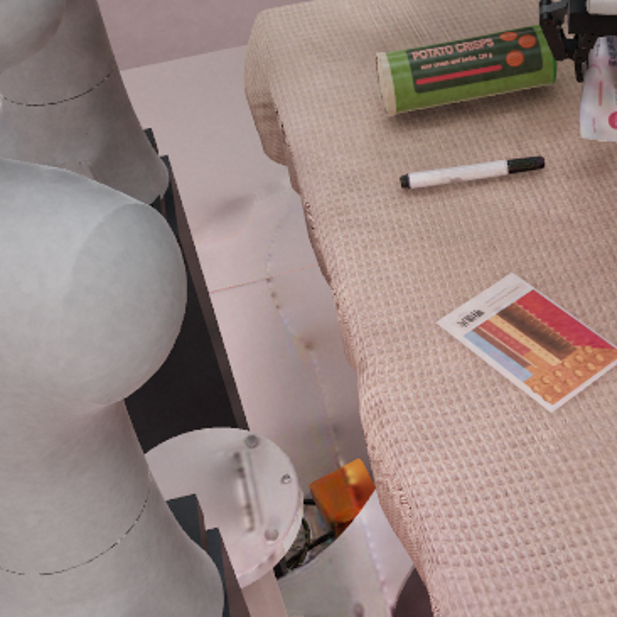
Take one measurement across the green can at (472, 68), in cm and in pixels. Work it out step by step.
Physical size ≈ 6.2 cm
Opposite edges: (467, 38), (478, 97)
Size in pixels = √((478 − 467)² + (97 − 38)²) = 60 px
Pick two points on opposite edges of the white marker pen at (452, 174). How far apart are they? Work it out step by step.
Physical size ≈ 10.7 cm
Opposite edges: (401, 182), (507, 167)
Size in pixels = √((507 − 401)² + (182 − 167)²) = 107 px
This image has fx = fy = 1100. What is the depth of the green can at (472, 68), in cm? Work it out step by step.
Distance = focal length × physical size / size in pixels = 1100 × 6.2 / 60 = 113.7 cm
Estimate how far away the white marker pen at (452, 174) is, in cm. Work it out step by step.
Distance = focal length × physical size / size in pixels = 1100 × 10.7 / 107 = 110.0 cm
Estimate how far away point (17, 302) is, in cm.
45.6
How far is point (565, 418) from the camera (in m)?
0.88
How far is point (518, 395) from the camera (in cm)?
90.2
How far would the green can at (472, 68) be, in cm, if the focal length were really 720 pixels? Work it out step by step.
Distance = focal length × physical size / size in pixels = 720 × 6.2 / 60 = 74.4 cm
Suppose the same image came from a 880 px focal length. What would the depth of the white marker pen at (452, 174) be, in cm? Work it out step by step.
Distance = focal length × physical size / size in pixels = 880 × 10.7 / 107 = 88.0 cm
